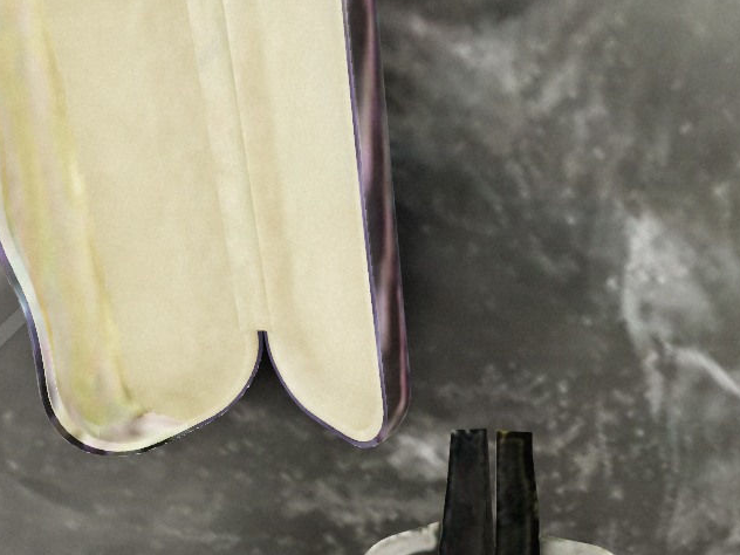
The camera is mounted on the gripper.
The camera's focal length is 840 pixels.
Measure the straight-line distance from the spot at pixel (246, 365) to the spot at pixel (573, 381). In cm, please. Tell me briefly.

~10.7 centimetres

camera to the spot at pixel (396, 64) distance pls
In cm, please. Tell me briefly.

It's 24.5 centimetres away.

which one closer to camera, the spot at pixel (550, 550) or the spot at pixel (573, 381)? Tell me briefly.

The spot at pixel (550, 550), it seems.

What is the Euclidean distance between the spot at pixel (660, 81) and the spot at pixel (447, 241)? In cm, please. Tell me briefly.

approx 8.1 centimetres

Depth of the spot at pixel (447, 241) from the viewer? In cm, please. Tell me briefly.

Depth: 26.3 centimetres.

